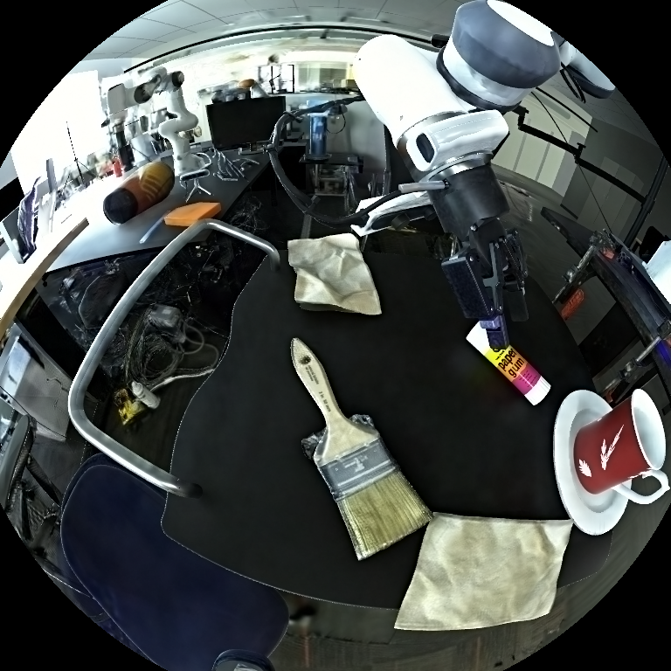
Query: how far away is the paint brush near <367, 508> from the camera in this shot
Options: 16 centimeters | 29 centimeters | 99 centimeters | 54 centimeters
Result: 16 centimeters
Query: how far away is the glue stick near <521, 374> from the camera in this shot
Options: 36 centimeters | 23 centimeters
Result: 23 centimeters
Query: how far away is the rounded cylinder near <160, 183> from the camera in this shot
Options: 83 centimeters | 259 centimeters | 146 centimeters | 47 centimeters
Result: 83 centimeters
